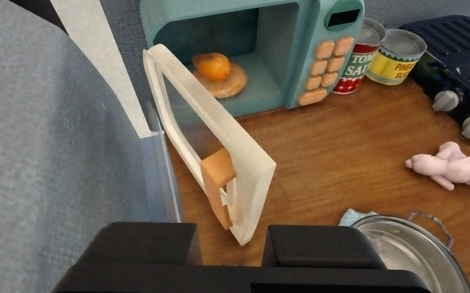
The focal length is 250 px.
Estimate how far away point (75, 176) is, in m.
0.262
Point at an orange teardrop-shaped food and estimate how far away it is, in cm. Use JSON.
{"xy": [220, 68], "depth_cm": 30.2}
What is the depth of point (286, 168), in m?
0.295
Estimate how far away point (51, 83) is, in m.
0.279
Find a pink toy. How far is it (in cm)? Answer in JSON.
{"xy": [459, 170], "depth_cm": 27.3}
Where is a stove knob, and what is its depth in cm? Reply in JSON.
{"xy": [443, 104], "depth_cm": 34.1}
